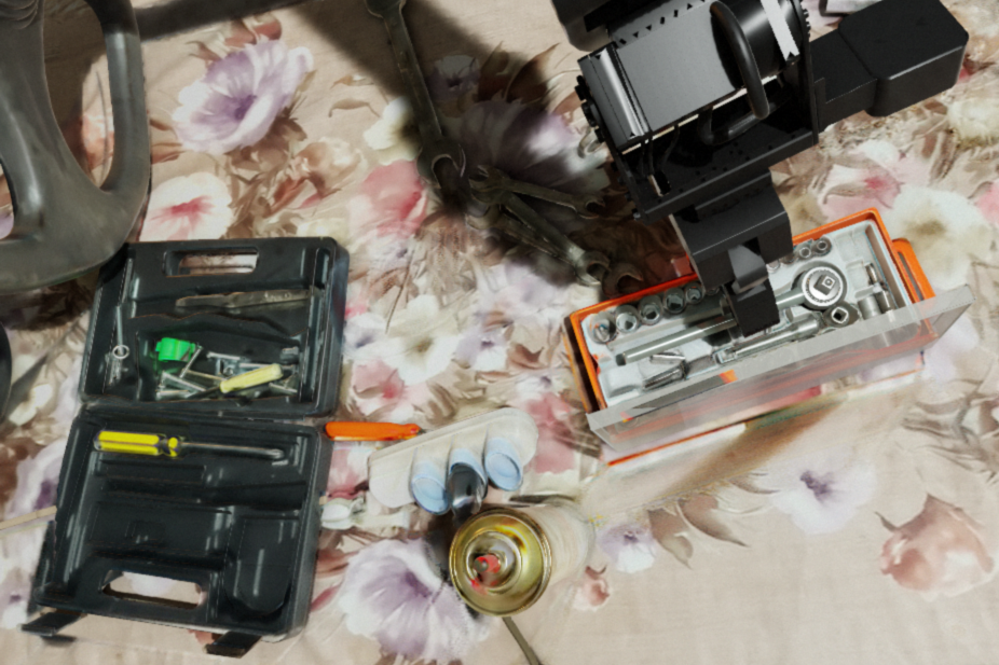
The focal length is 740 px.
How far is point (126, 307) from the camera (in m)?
0.67
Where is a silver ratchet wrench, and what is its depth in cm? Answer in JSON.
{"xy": [828, 280], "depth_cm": 53.1}
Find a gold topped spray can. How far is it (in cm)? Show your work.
Location: (546, 549)
Edges: (483, 510), (545, 590)
Apparent span = sqrt((545 - 483)^2 + (590 - 510)^2) = 101 px
Physical span: about 5.7 cm
Distance = focal length * physical span / apparent span = 740 * 5.7 / 101 = 41.8 cm
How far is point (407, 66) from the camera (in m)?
0.68
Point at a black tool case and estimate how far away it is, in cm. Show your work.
Location: (250, 501)
Edges: (165, 626), (229, 238)
Apparent span = sqrt((229 - 165)^2 + (626 - 238)^2) = 393 px
Physical span: about 32.8 cm
Distance = focal length * physical span / apparent span = 740 * 32.8 / 393 = 61.8 cm
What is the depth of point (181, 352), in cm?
63.7
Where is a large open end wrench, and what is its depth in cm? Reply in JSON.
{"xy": [440, 144], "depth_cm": 65.6}
